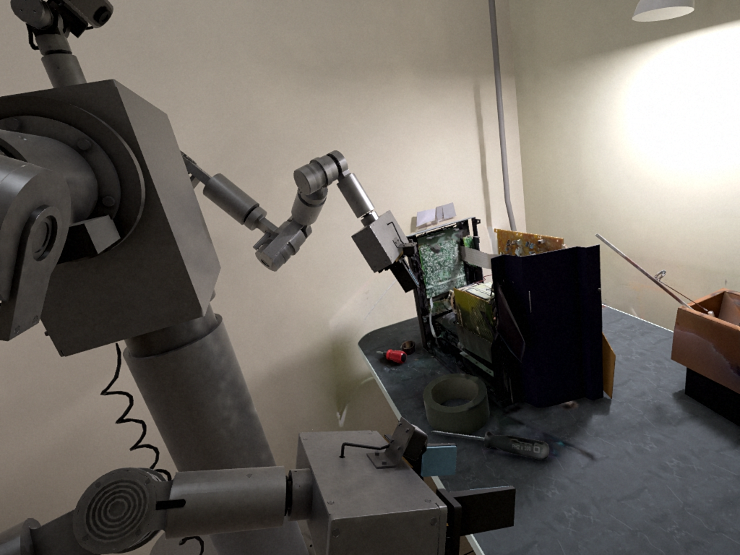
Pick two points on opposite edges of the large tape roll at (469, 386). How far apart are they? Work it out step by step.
Actual span ≈ 11.4 cm
Edges: (425, 408), (487, 400)
Apparent span = √((487 - 425)² + (408 - 400)²) = 63 px
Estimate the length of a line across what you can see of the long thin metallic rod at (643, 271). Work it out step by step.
Actual span ≈ 19.1 cm
Edges: (596, 234), (689, 308)
Apparent span = √((689 - 596)² + (308 - 234)²) = 119 px
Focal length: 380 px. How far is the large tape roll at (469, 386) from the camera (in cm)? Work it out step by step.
Depth = focal length × actual span / apparent span = 380 × 11.4 / 63 = 68.8 cm
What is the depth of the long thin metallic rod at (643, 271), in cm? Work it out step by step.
Depth = focal length × actual span / apparent span = 380 × 19.1 / 119 = 61.0 cm
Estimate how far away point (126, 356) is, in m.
0.591
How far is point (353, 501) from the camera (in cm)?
26.0
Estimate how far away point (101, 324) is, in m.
0.476
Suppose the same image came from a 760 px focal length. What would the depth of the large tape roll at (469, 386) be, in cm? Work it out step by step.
Depth = focal length × actual span / apparent span = 760 × 11.4 / 63 = 137.5 cm
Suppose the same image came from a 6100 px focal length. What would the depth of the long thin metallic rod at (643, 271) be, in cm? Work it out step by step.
Depth = focal length × actual span / apparent span = 6100 × 19.1 / 119 = 979.1 cm
